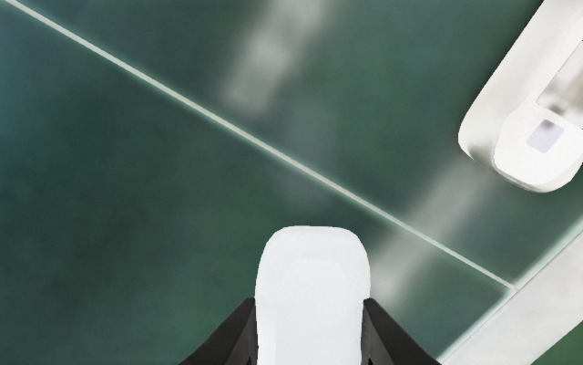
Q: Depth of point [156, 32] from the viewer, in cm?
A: 15.0 cm
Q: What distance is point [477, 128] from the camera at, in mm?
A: 150 mm
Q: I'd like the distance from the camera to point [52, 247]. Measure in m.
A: 0.189 m
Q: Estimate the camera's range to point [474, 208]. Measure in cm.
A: 17.7 cm
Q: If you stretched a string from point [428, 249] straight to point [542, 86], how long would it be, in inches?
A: 3.2 in
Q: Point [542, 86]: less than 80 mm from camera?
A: No
